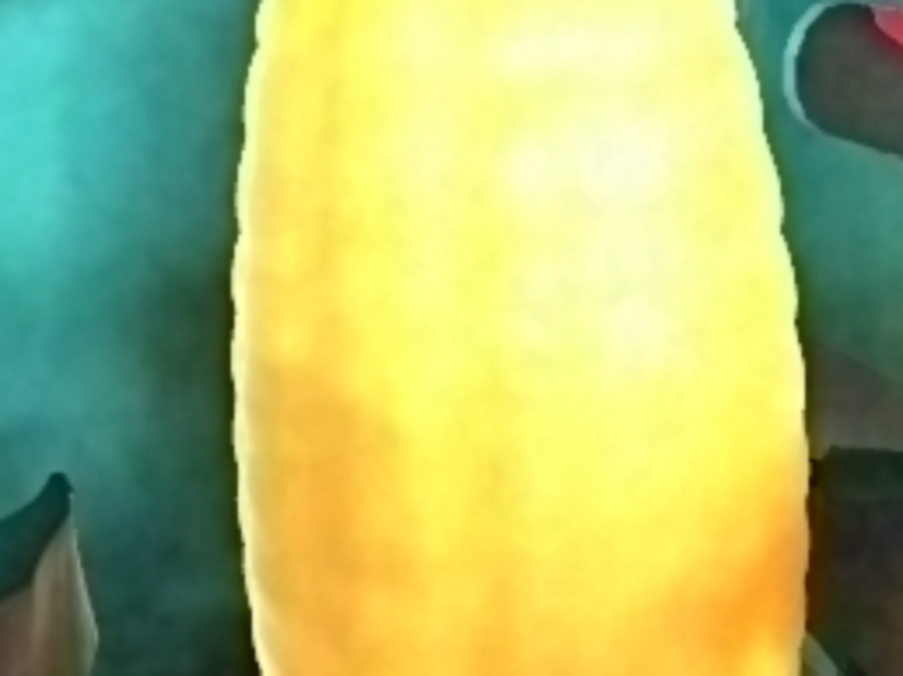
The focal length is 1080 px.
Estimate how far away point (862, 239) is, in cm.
9.0
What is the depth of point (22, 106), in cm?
8.8
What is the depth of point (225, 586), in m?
0.107
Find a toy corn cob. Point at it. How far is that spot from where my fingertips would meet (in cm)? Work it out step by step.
Where the fingertips would meet: at (441, 532), depth ≈ 8.0 cm
Toy corn cob: at (505, 327), depth ≈ 5.4 cm
Forward = object depth − fingertip depth = 5.4 − 8.0 = -2.6 cm
Right of the fingertips ≈ 0.2 cm
Down from the fingertips ≈ -1.9 cm
Distance = √(forward² + right² + down²) = √((-2.6)² + 0.2² + (-1.9)²) = 3.2 cm
